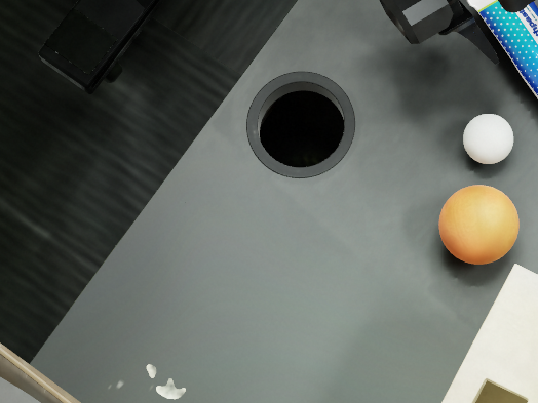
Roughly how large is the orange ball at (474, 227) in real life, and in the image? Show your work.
Physical size ≈ 6.2 cm
Edge pixels: (450, 252), (507, 196)
Apparent size = √((507 − 450)² + (252 − 196)²) = 80 px
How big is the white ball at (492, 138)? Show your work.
Physical size ≈ 4.0 cm
Edge pixels: (463, 138), (513, 138)
Apparent size = 513 − 463 = 50 px
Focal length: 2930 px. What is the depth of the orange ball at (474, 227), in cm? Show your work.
Depth = focal length × physical size / apparent size = 2930 × 6.2 / 80 = 227.1 cm
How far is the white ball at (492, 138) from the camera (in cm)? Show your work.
Depth = focal length × physical size / apparent size = 2930 × 4.0 / 50 = 234.4 cm
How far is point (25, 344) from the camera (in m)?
3.057
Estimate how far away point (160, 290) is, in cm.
231.2
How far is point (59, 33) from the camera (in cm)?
305.8
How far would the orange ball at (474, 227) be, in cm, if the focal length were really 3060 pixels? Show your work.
Depth = focal length × physical size / apparent size = 3060 × 6.2 / 80 = 237.2 cm
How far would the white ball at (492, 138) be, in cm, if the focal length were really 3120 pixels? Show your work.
Depth = focal length × physical size / apparent size = 3120 × 4.0 / 50 = 249.6 cm
